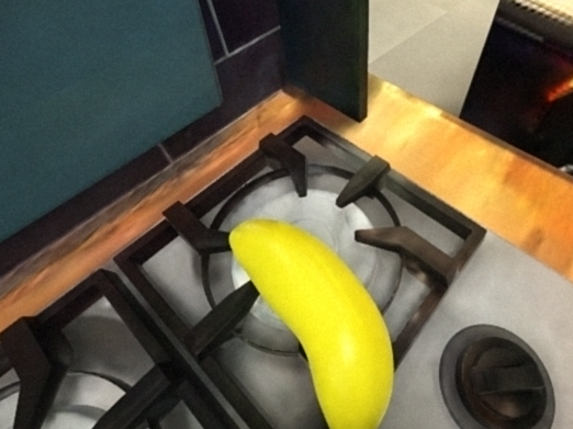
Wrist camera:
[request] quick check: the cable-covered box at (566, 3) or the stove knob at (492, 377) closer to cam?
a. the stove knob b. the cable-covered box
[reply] a.
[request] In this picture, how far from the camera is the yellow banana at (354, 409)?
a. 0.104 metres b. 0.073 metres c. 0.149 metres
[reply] a.
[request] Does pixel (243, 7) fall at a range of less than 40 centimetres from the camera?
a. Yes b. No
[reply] a.
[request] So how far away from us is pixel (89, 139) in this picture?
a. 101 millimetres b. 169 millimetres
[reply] b.
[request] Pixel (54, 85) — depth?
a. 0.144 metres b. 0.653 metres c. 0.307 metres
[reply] a.
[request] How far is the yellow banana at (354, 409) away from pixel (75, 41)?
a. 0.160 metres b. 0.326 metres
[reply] a.
